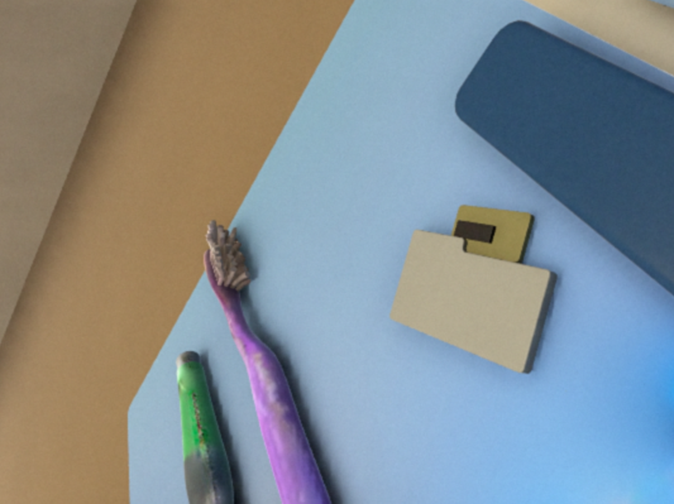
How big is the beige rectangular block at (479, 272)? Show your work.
Actual span: about 3.2 cm
Edge pixels: (459, 348), (498, 208)
Span in pixels = sqrt((498 - 459)^2 + (348 - 208)^2) = 145 px
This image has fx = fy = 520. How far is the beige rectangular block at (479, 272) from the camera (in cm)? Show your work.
Distance from the camera = focal length * actual span / span in pixels = 520 * 3.2 / 145 = 11.5 cm
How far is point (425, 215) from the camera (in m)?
0.137
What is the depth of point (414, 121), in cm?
15.0
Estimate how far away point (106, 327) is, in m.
0.347
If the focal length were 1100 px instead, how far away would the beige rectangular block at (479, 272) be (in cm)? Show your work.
Distance from the camera = focal length * actual span / span in pixels = 1100 * 3.2 / 145 = 24.3 cm
